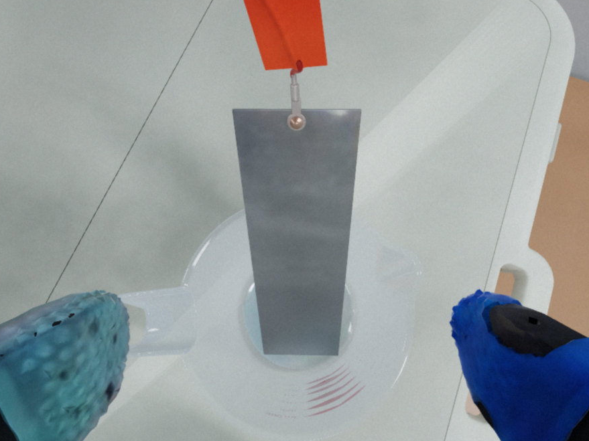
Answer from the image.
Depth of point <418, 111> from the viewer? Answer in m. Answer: 0.260m.
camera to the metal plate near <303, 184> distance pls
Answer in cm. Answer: 14.3cm.
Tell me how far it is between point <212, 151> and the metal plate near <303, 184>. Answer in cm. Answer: 13.2cm.
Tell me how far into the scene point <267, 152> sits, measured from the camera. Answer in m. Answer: 0.135m.
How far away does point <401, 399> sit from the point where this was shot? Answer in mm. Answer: 216mm.
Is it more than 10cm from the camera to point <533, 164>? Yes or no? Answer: Yes.
